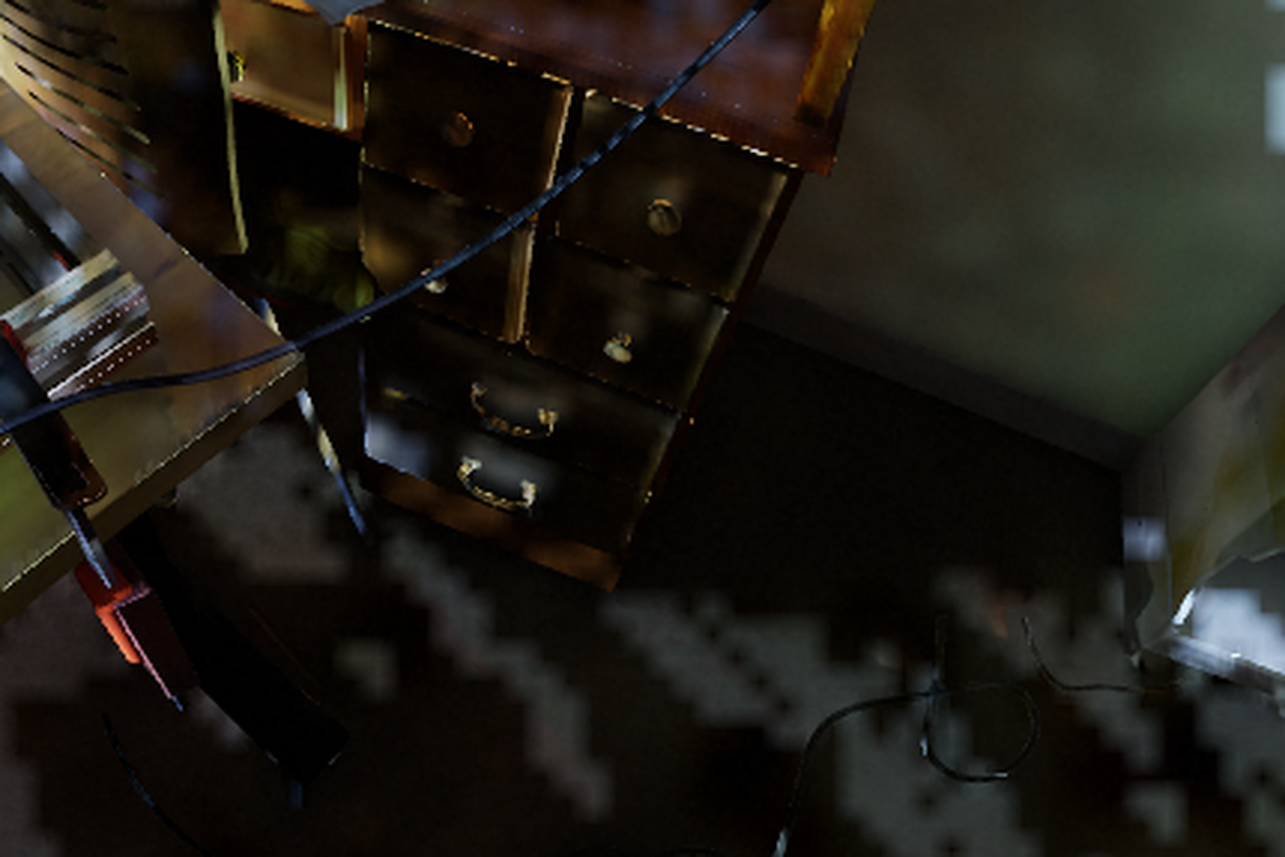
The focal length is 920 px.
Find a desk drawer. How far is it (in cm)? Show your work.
Location: (602, 323)
Opposite edges: (538, 291), (710, 357)
Size in pixels = √((710 - 538)² + (357 - 291)²) = 184 px
True size ≈ 16.6 cm
Depth = focal length × true size / size in pixels = 920 × 16.6 / 184 = 83.0 cm
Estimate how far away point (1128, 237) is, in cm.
123.2
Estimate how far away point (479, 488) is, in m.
1.104
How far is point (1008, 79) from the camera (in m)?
1.136
